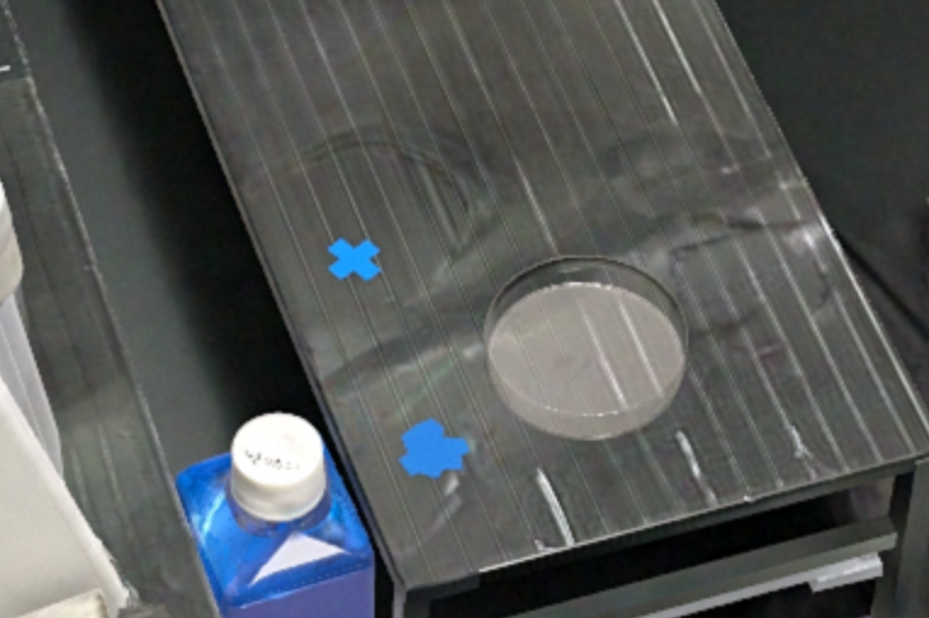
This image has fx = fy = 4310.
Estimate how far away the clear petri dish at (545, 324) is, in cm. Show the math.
Real size: about 9.0 cm
Edges: (484, 347), (688, 347)
Size in pixels = 688 - 484 = 204 px
Depth = focal length * real size / size in pixels = 4310 * 9.0 / 204 = 190.1 cm
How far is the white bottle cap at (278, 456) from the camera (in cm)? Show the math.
Real size: about 4.5 cm
Edges: (278, 414), (278, 520)
Size in pixels = 520 - 414 = 106 px
Depth = focal length * real size / size in pixels = 4310 * 4.5 / 106 = 183.0 cm
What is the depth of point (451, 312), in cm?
192.2
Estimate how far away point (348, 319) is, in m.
1.92
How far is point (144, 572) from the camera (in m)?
1.82
